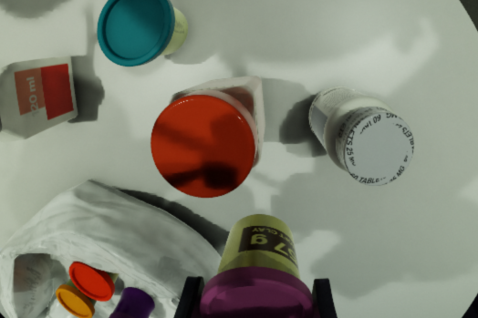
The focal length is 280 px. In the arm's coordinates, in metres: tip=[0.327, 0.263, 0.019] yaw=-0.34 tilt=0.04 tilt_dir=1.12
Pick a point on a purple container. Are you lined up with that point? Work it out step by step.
Purple container: pixel (131, 309)
Going straight down, the gripper lands at: (260, 247)
Gap right in the picture ≈ -0.152 m
Gap up in the picture ≈ -0.138 m
Picture right, in the arm's axes = (cos(yaw), sin(yaw)) = (cos(-0.34), sin(-0.34)) = (0.943, -0.333)
Picture up, in the arm's axes = (-sin(yaw), cos(yaw)) = (0.333, 0.943)
Move = gap right × picture right + gap up × picture up = -0.152 × (0.943, -0.333) + (-0.138) × (0.333, 0.943) = (-0.189, -0.080) m
Target = tip + move = (0.327, 0.263) + (-0.189, -0.080) = (0.138, 0.183) m
Length of the move = √((-0.189)² + (-0.080)²) = 0.205 m
Lined up (within 0.02 m)? 0.205 ≥ 0.02, so no
